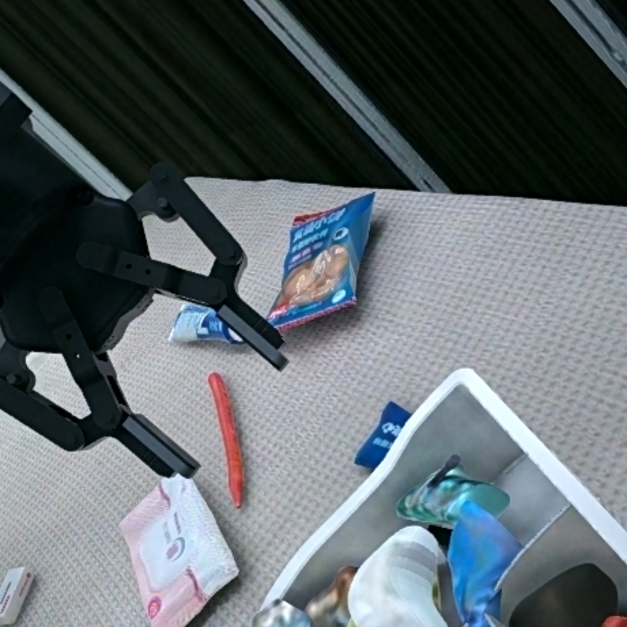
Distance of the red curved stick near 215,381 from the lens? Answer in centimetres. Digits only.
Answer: 100.3
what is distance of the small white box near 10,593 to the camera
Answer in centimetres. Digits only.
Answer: 99.2
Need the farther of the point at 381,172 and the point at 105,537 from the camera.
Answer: point at 381,172
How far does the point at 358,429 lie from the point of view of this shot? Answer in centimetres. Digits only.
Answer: 83.0
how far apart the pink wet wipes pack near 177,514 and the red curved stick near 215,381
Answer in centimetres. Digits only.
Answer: 17.0
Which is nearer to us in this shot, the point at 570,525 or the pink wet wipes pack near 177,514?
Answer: point at 570,525
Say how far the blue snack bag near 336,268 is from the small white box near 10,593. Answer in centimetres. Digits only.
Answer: 46.7
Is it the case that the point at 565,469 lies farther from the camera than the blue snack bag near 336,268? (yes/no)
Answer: no
